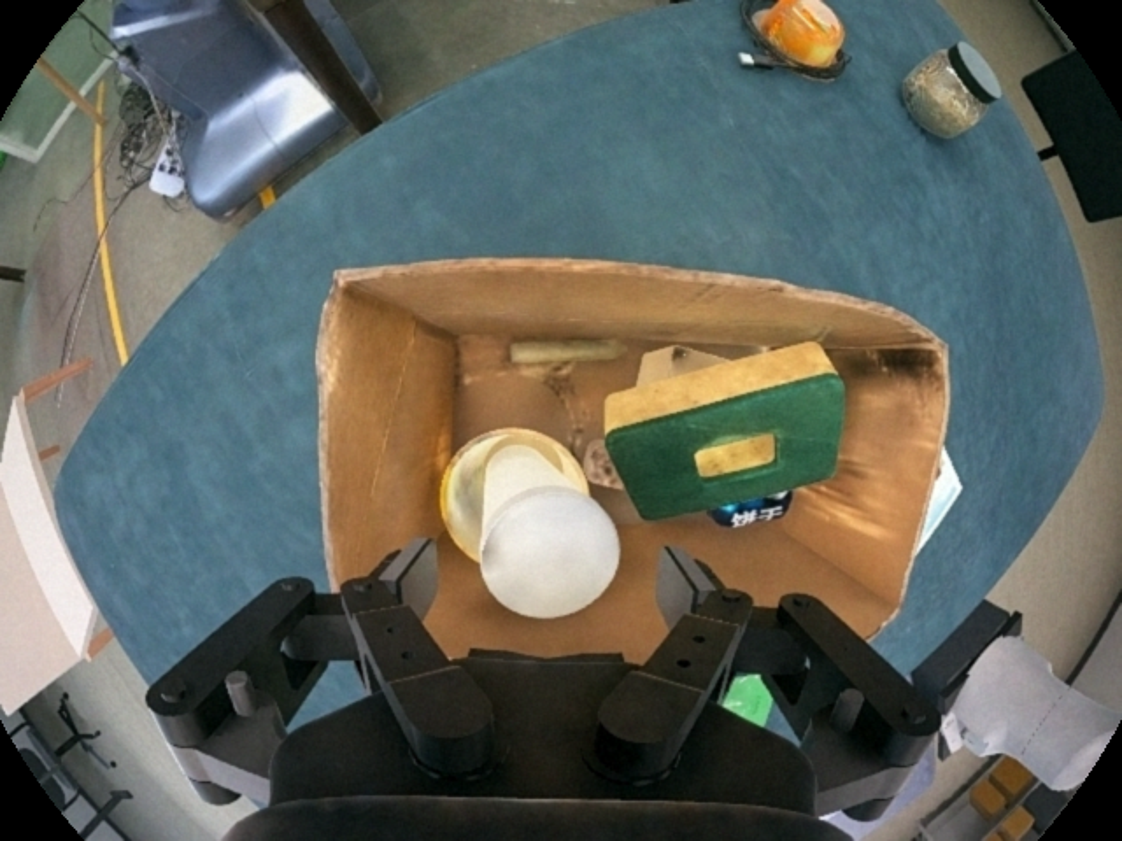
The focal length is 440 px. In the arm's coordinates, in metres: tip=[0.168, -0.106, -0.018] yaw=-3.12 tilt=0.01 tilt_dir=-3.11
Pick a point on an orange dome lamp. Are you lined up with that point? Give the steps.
Orange dome lamp: pixel (816, 32)
Where the gripper would land: (547, 555)
Gap right in the image ≈ 0.202 m
Gap up in the image ≈ 0.372 m
Image right, in the arm's axes = (cos(yaw), sin(yaw)) = (cos(-3.12), sin(-3.12)) = (-1.000, -0.022)
Image up, in the arm's axes = (-sin(yaw), cos(yaw)) = (0.022, -1.000)
Move = gap right × image right + gap up × image up = 0.202 × (-1.000, -0.022) + 0.372 × (0.022, -1.000) = (-0.194, -0.376) m
New position = tip + move = (0.168, -0.106) + (-0.194, -0.376) = (-0.026, -0.482) m
Distance to move = √((-0.194)² + (-0.376)²) = 0.423 m
Lined up (within 0.02 m)? 0.423 ≥ 0.02, so no
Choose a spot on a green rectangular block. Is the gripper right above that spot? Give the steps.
Green rectangular block: pixel (784, 407)
Where the gripper would land: (547, 555)
Gap right in the image ≈ 0.096 m
Gap up in the image ≈ 0.058 m
Image right, in the arm's axes = (cos(yaw), sin(yaw)) = (cos(-3.12), sin(-3.12)) = (-1.000, -0.022)
Image up, in the arm's axes = (-sin(yaw), cos(yaw)) = (0.022, -1.000)
Move = gap right × image right + gap up × image up = 0.096 × (-1.000, -0.022) + 0.058 × (0.022, -1.000) = (-0.095, -0.060) m
New position = tip + move = (0.168, -0.106) + (-0.095, -0.060) = (0.073, -0.166) m
Distance to move = √((-0.095)² + (-0.060)²) = 0.112 m
Lined up (within 0.02 m)? 0.112 ≥ 0.02, so no
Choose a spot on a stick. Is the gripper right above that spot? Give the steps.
Stick: pixel (551, 349)
Where the gripper would land: (547, 555)
Gap right in the image ≈ -0.001 m
Gap up in the image ≈ 0.082 m
Image right, in the arm's axes = (cos(yaw), sin(yaw)) = (cos(-3.12), sin(-3.12)) = (-1.000, -0.022)
Image up, in the arm's axes = (-sin(yaw), cos(yaw)) = (0.022, -1.000)
Move = gap right × image right + gap up × image up = -0.001 × (-1.000, -0.022) + 0.082 × (0.022, -1.000) = (0.003, -0.082) m
New position = tip + move = (0.168, -0.106) + (0.003, -0.082) = (0.171, -0.188) m
Distance to move = √(0.003² + (-0.082)²) = 0.082 m
Lined up (within 0.02 m)? 0.082 ≥ 0.02, so no
